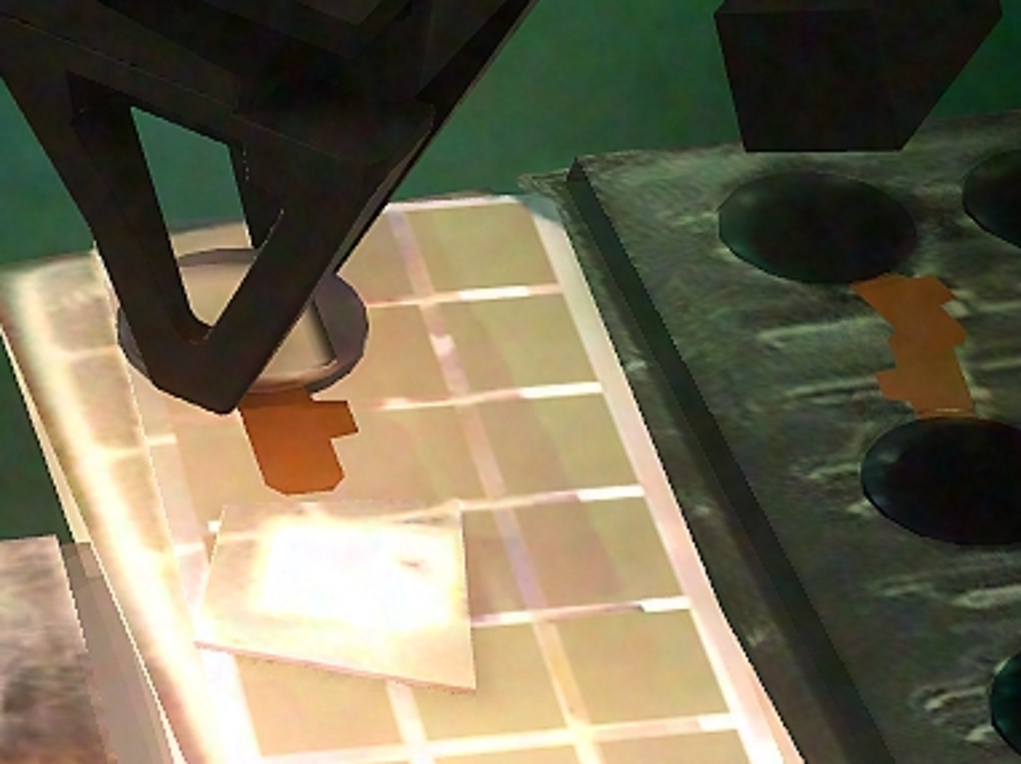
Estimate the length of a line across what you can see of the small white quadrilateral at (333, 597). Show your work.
Physical span ≈ 4.7 cm
Edge pixels: (203, 597), (467, 597)
Span in pixels = 467 − 203 = 264 px
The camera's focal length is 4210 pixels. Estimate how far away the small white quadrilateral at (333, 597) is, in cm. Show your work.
Distance = focal length × physical span ÷ span in pixels = 4210 × 4.7 ÷ 264 = 75.0 cm
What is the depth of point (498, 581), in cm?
74.8
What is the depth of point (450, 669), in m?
0.726
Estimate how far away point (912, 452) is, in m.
0.821
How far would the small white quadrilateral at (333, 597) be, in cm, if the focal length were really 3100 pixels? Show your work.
Distance = focal length × physical span ÷ span in pixels = 3100 × 4.7 ÷ 264 = 55.2 cm
